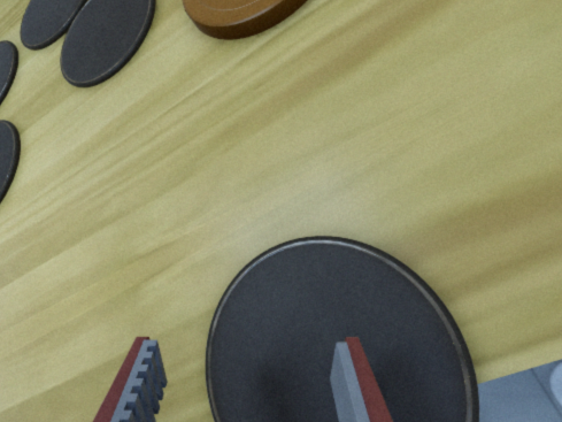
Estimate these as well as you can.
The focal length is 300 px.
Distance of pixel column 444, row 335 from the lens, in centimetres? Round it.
11 centimetres.
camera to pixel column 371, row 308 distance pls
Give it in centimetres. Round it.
Looks like 12 centimetres.
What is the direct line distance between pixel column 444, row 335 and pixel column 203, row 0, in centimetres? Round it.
Straight line: 24 centimetres.
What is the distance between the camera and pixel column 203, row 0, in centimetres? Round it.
20 centimetres, roughly.
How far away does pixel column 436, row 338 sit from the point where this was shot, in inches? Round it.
Pixel column 436, row 338 sits about 5 inches away.
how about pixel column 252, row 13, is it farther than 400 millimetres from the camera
nope
